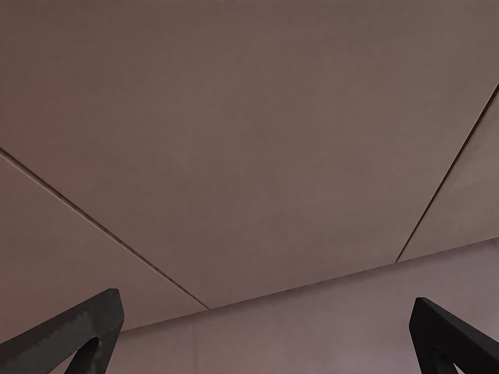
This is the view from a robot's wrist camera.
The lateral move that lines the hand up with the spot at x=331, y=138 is 5.6 cm right.
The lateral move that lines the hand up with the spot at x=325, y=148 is 5.1 cm right.
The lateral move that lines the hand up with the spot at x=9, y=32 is 14.6 cm left.
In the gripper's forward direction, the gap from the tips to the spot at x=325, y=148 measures 21.8 cm.
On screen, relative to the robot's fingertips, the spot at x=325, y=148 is higher.
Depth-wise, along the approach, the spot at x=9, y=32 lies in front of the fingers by 10.8 cm.
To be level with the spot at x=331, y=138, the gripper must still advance 21.2 cm.
